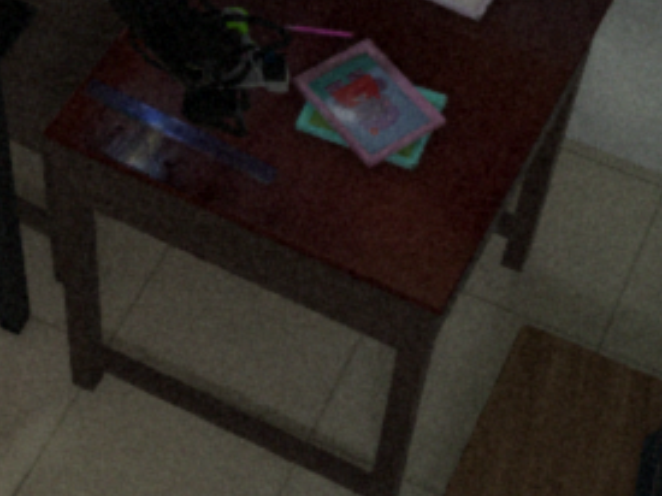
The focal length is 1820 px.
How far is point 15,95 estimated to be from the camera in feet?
9.95

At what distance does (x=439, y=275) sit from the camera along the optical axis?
2.48m

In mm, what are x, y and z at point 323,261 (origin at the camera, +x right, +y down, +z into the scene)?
(-10, 18, 2492)

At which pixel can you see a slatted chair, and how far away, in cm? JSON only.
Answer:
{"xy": [559, 461], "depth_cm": 271.9}

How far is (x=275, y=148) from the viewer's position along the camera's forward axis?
258.5cm

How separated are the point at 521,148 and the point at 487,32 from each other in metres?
0.22

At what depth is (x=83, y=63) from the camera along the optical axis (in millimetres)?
3078

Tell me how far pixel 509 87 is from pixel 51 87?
0.82 meters

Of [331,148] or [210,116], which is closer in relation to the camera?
[210,116]

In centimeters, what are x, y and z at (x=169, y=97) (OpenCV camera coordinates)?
(-23.3, -21.7, 262.3)

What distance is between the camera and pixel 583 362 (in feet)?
9.24

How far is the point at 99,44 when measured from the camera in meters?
3.10

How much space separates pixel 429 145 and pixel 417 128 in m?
0.03

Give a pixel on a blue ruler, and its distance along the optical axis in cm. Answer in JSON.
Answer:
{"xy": [157, 119], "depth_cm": 259.6}

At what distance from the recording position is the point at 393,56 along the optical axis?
269.3cm

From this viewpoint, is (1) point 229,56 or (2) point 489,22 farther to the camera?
(2) point 489,22

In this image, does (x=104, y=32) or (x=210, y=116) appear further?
(x=104, y=32)

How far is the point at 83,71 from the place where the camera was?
10.071 feet

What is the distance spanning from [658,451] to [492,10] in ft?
2.33
